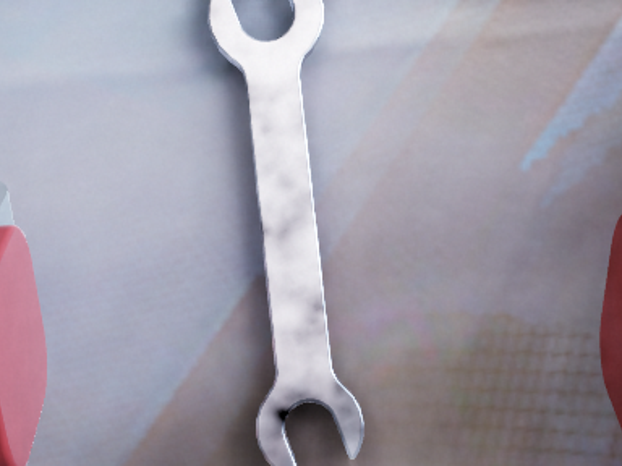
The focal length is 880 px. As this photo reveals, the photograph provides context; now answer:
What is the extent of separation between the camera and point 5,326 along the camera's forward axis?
118mm

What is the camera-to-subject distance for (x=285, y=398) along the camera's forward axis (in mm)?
202

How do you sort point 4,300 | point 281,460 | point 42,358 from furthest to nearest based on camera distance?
point 281,460 > point 42,358 > point 4,300

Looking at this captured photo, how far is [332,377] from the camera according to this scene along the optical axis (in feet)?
0.66

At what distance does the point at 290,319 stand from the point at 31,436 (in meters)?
0.08

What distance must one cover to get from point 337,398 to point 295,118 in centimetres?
6.6

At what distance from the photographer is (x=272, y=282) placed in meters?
0.20

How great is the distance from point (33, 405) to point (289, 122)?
99 mm

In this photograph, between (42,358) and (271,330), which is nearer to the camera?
(42,358)

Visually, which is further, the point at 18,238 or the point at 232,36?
the point at 232,36

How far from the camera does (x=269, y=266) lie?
204 millimetres

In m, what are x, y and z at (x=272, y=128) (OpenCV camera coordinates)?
(-0.009, -0.025, 0.206)

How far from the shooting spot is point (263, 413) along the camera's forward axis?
0.20 m

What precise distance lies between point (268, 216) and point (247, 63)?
0.04 m

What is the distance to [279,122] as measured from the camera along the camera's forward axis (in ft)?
0.68

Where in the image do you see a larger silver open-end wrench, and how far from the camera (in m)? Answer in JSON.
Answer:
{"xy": [284, 282], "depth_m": 0.204}

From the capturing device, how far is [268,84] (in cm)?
20.7

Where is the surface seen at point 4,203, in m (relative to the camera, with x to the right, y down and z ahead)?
(-0.046, -0.005, 0.131)
